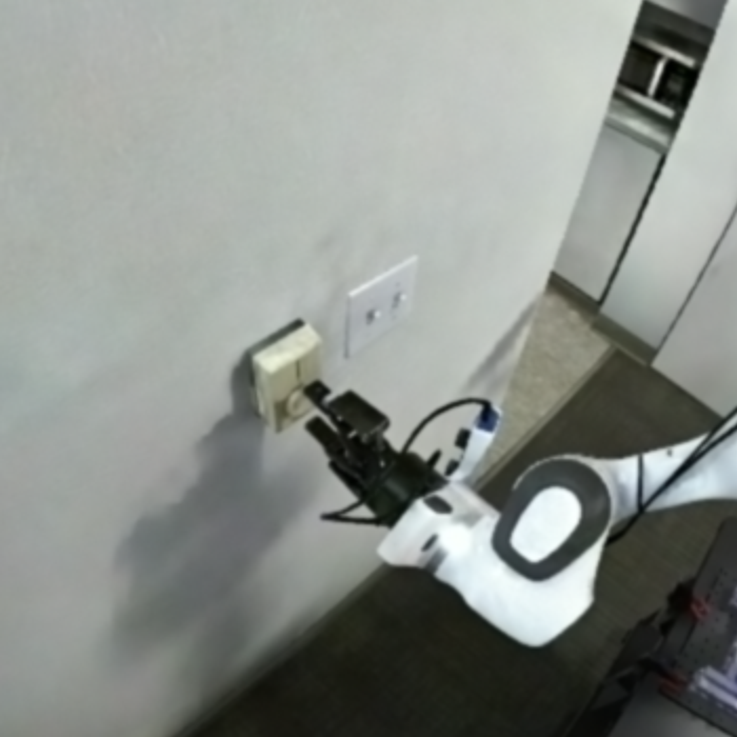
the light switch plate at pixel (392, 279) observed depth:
71 cm
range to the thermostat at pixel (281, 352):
60 cm
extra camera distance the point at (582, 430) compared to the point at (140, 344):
164 cm
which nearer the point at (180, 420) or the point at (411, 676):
The point at (180, 420)
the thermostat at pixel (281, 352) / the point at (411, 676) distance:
131 cm
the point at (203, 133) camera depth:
40 cm
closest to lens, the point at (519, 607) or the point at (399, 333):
The point at (519, 607)
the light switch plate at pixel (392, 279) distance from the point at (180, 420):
30 cm
